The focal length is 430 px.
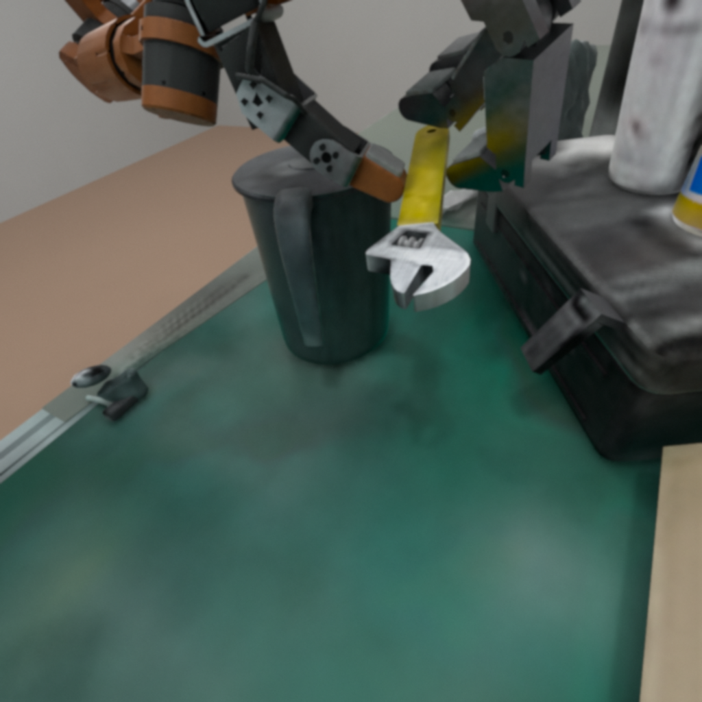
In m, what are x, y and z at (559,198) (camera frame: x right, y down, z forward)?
(0.192, -0.140, 0.399)

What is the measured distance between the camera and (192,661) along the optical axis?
26.8 cm

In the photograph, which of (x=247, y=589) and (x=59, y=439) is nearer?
(x=247, y=589)

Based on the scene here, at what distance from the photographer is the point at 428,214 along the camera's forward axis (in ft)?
0.763

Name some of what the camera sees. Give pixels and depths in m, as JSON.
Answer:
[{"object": "grey pitcher", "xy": [315, 325], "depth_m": 0.343}, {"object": "yellow adjustable wrench", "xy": [407, 265], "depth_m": 0.203}]

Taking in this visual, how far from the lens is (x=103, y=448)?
1.319 feet

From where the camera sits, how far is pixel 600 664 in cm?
24.5

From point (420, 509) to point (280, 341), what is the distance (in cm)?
24.9

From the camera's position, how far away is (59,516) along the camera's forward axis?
0.354 m

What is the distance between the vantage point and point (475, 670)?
24.9cm

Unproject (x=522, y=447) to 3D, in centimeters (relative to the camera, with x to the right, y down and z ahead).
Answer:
(14.0, 7.9, 35.4)

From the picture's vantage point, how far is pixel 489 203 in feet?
1.615

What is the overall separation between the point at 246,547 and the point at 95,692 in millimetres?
114

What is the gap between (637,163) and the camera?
1.219ft

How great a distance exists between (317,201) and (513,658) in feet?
1.055

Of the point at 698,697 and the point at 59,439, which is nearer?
the point at 698,697

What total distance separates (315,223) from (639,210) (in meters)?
0.274

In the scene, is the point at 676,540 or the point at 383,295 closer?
the point at 676,540
